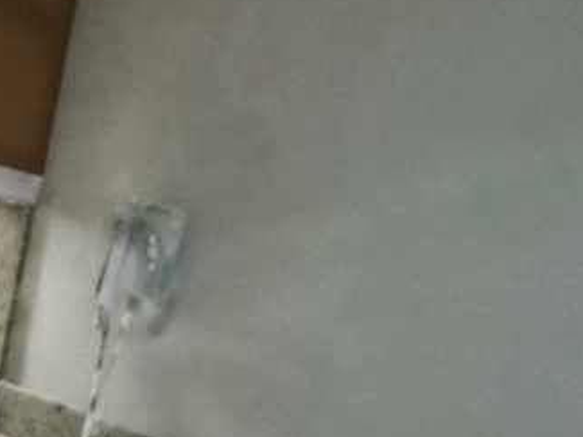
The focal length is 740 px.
<question>Not the pixel distance, the real one: how far is the spot at pixel [268, 403] from the spot at pixel [356, 239]? Roughly is fine.</question>
<answer>Around 0.3 m.</answer>
<question>Less than 3 m from the camera: is that where the spot at pixel [225, 280] is? Return a boolean.</question>
<answer>True</answer>
<question>Is it the case that the spot at pixel [565, 375] is closer to the camera than the spot at pixel [4, 172]? Return a boolean.</question>
<answer>True</answer>
<question>In this picture, how far from the camera is the spot at pixel [356, 239]? Roughly is fine.</question>
<answer>Around 1.2 m.</answer>
<question>i need the depth for the spot at pixel [191, 83]
Roughly is fine.</question>
<answer>Around 1.4 m.</answer>
